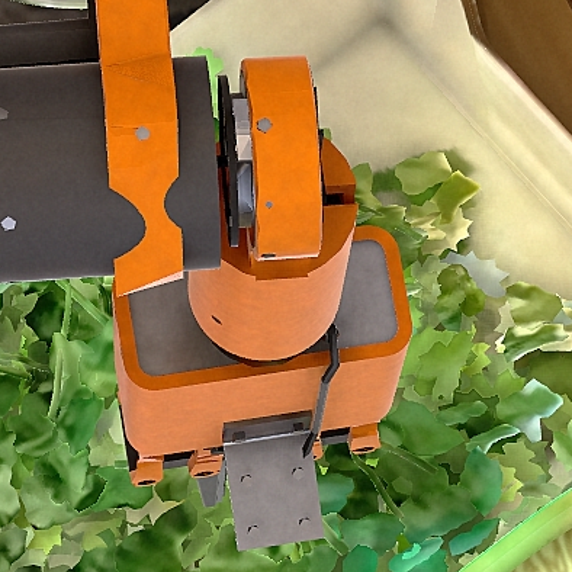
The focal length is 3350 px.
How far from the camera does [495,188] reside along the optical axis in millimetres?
1308

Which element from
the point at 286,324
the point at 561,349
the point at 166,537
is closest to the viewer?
the point at 286,324

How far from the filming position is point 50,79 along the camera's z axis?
0.823m

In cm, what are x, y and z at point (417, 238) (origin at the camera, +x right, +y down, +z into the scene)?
(5.0, -1.8, 126.3)

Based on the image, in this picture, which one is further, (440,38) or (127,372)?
(440,38)

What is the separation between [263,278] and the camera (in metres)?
0.867

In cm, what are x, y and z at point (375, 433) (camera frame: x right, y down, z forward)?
(2.9, 4.7, 107.7)

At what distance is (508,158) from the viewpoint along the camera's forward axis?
1.311 meters

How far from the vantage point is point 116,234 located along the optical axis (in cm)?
81.7

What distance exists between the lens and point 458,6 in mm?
1297

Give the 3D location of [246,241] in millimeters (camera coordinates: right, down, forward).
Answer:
(-10, -12, 869)

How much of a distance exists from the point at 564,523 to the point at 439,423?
6.1 centimetres

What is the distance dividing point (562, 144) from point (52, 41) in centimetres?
47.8

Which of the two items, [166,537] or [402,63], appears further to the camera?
[402,63]

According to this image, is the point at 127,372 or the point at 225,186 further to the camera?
the point at 127,372

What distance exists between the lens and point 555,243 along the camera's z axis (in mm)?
1302

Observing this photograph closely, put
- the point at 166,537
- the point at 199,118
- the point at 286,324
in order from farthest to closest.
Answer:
the point at 166,537, the point at 286,324, the point at 199,118

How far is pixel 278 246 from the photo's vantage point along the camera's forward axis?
82.9 centimetres

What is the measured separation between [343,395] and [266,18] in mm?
317

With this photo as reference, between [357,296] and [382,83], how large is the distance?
357mm

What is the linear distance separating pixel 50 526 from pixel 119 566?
0.029 m

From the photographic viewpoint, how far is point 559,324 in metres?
1.253

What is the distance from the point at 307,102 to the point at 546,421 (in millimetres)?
449
